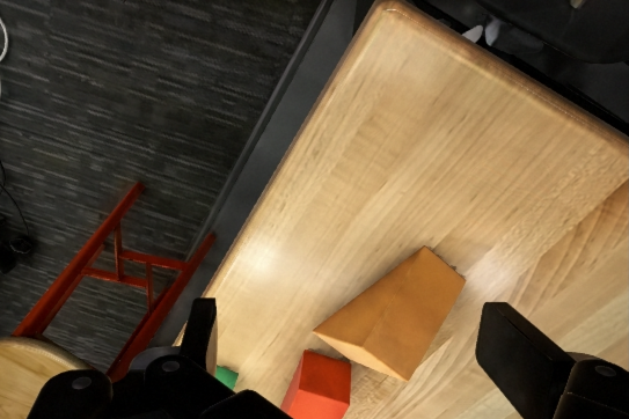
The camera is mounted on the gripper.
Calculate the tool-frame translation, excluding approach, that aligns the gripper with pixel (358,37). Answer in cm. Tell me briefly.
It's 2.3 cm to the right and 9.7 cm up.
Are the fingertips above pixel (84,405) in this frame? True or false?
True.
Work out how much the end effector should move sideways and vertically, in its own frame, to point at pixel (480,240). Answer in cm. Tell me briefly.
Shift 10.3 cm to the right and 1.3 cm down.
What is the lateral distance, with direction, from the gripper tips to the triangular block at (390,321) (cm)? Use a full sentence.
The left/right displacement of the triangular block at (390,321) relative to the tool tip is 4.9 cm to the right.
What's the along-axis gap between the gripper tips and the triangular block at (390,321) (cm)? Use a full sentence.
The axial distance from the jaws to the triangular block at (390,321) is 9.6 cm.
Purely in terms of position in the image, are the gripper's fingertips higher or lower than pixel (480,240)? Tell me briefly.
The gripper's fingertips are lower in the image.
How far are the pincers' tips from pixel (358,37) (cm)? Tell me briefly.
The separation between the fingertips and pixel (358,37) measures 14.6 cm.
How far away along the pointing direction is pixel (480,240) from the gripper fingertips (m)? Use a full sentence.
The forward distance from the fingertips along the tool axis to pixel (480,240) is 0.112 m.
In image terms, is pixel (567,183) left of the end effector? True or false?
False
